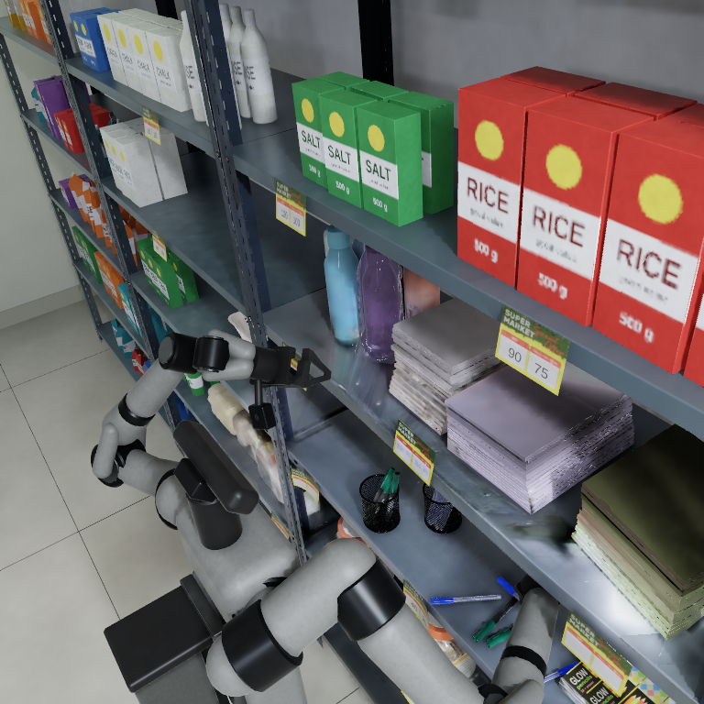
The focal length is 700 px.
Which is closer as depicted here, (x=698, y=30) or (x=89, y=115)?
(x=698, y=30)

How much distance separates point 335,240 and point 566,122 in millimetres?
702

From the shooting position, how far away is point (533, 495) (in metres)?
1.03

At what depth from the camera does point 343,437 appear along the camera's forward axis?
1795mm

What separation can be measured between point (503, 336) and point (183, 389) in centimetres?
199.3

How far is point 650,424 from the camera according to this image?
1.19 m

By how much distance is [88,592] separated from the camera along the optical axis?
2538 mm

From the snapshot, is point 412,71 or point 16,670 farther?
point 16,670

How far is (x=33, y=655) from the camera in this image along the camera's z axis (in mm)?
2348

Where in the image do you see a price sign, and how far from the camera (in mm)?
[423,458], 1151 mm

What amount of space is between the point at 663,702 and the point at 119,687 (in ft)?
5.66

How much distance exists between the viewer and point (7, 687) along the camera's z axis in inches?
89.12

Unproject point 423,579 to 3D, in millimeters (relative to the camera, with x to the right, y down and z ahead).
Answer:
(145, 465, 1427)

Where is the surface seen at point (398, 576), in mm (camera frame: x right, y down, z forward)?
(97, 469, 1464)

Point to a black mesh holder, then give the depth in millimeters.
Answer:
[456,519], 1505 millimeters

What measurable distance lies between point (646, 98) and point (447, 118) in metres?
0.32

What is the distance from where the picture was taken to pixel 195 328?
2258 mm

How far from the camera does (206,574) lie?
0.95 m

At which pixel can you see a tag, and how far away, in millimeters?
[595, 656], 916 millimeters

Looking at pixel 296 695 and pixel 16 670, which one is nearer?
pixel 296 695
